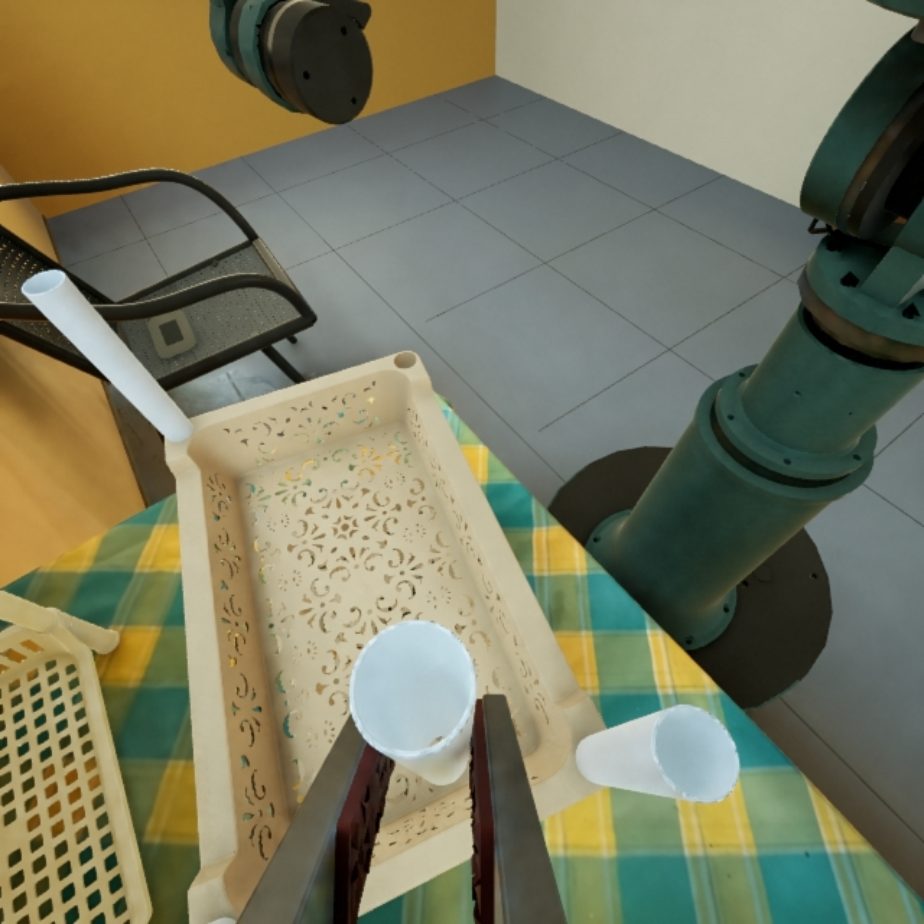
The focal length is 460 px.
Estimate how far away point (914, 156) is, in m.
0.263
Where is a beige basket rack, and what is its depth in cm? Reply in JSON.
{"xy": [513, 617], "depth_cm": 23.5}
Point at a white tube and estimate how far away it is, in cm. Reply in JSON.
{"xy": [176, 428], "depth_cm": 28.6}
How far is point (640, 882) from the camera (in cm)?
30.6
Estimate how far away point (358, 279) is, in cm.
176.0
